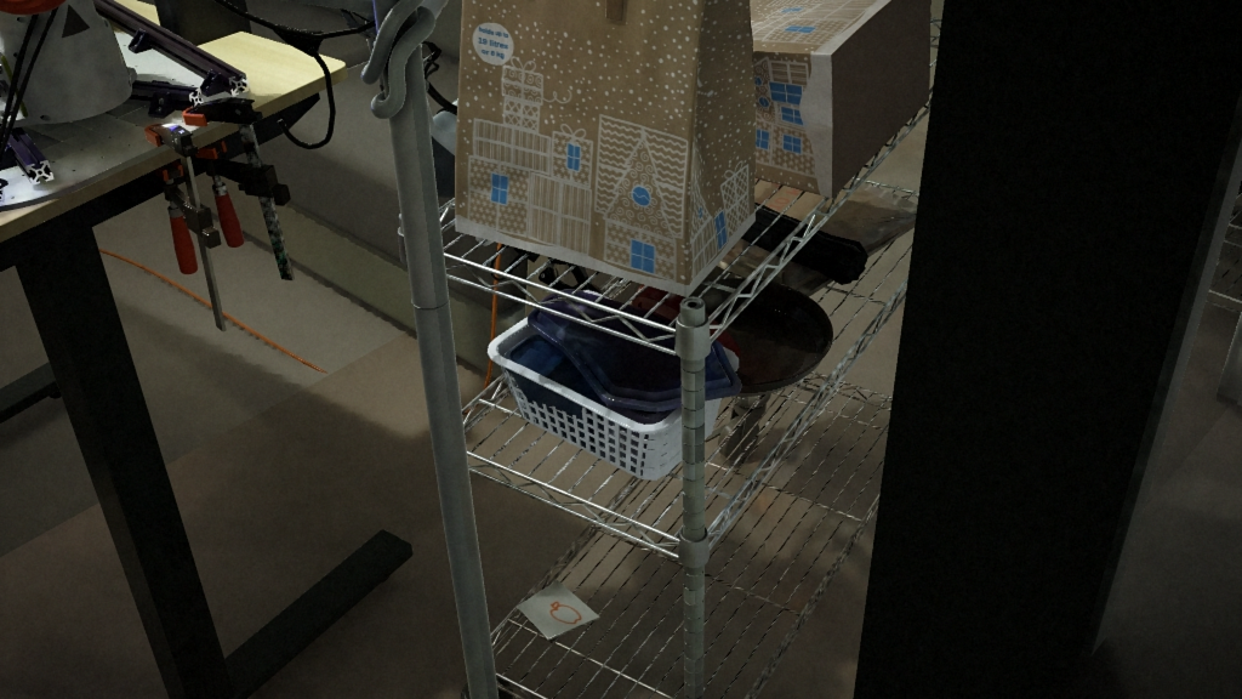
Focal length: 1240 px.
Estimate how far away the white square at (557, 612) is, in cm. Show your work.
Physical size ~ 8.6 cm
Edges: (535, 627), (579, 598)
Size in pixels = sqrt((579 - 535)**2 + (627 - 598)**2) = 53 px
Depth = focal length * physical size / size in pixels = 1240 * 8.6 / 53 = 201.2 cm
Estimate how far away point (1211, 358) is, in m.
2.86
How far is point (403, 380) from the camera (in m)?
2.87
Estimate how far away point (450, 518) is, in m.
1.10
